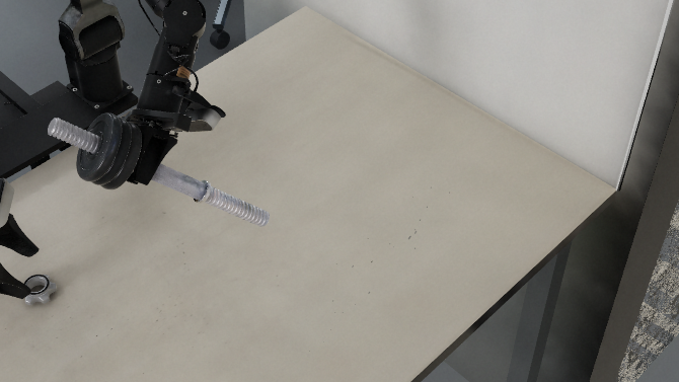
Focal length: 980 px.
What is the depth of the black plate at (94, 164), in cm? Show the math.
Physical span ≈ 9.3 cm
Opposite edges: (85, 181), (113, 114)
Span in the image = √((113 - 85)² + (181 - 114)²) = 73 px
Distance = focal length · physical span / span in the image = 980 · 9.3 / 73 = 124.8 cm
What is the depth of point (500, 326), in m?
1.938
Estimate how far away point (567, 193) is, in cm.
151.6
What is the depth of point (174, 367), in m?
1.310
